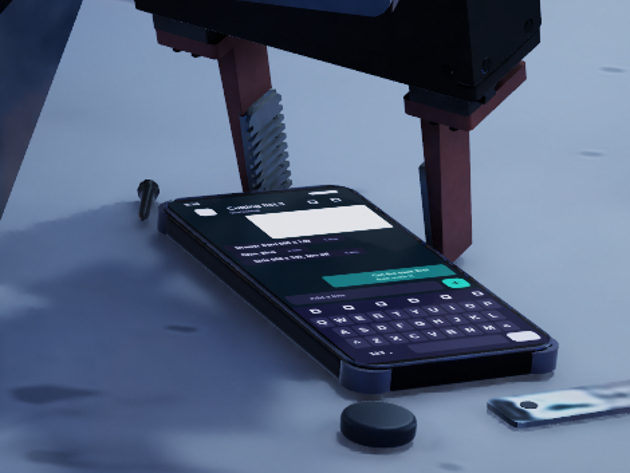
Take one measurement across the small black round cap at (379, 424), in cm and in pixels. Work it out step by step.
Physical size ≈ 2.3 cm
Edges: (340, 424), (416, 424)
Apparent size = 416 - 340 = 76 px
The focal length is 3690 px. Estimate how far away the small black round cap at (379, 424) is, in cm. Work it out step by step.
Depth = focal length × physical size / apparent size = 3690 × 2.3 / 76 = 111.7 cm
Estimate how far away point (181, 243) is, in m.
1.270
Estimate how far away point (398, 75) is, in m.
1.219
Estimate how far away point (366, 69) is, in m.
1.226
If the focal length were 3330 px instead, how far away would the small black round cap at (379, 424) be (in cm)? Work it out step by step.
Depth = focal length × physical size / apparent size = 3330 × 2.3 / 76 = 100.8 cm
